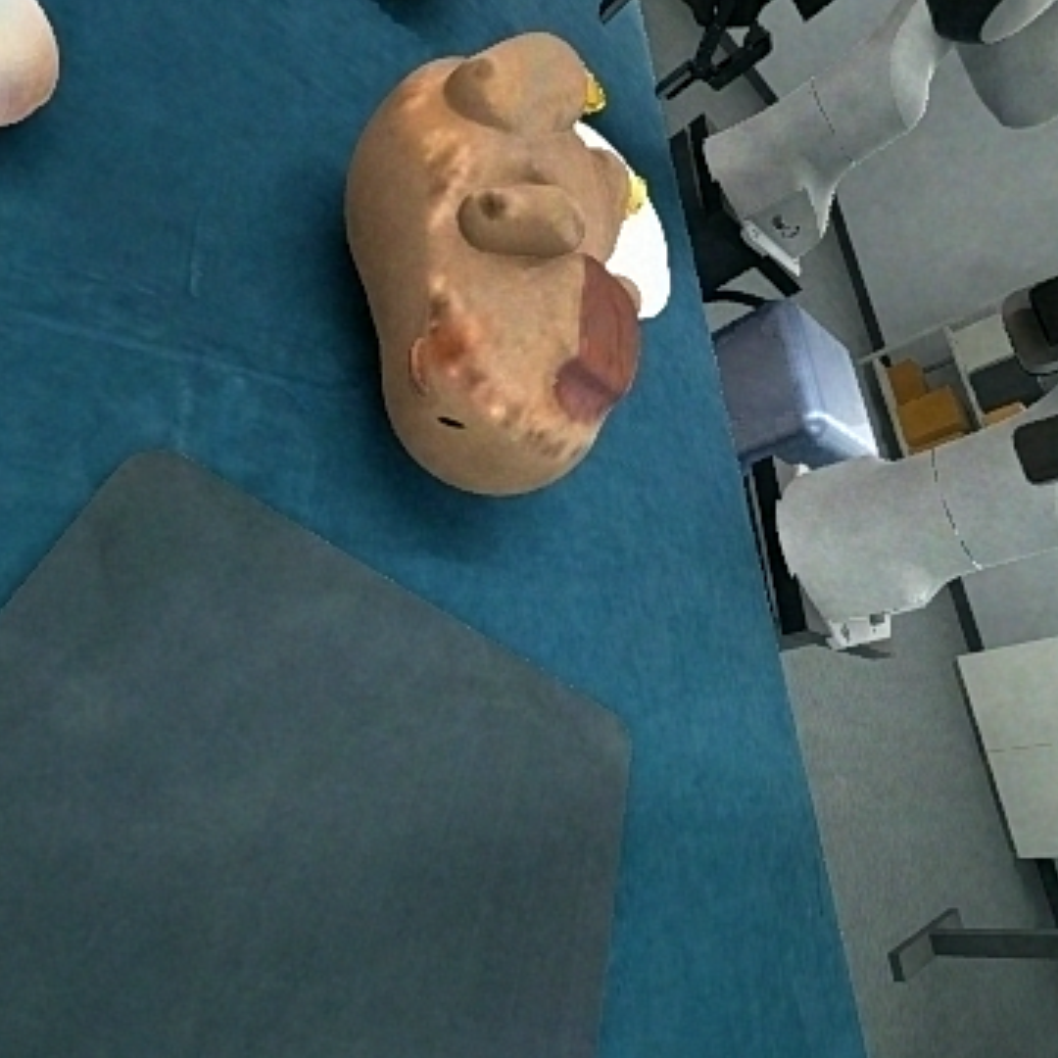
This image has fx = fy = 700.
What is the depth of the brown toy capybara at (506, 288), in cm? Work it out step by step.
True size ≈ 19.5 cm
Endpoints: (454, 56), (551, 481)
Size in pixels = √((551 − 454)² + (481 − 56)²) = 436 px
Depth = focal length × true size ÷ size in pixels = 700 × 19.5 ÷ 436 = 31.3 cm
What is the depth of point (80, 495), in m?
0.24
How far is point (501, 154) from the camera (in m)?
0.30
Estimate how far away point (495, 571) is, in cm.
37.9
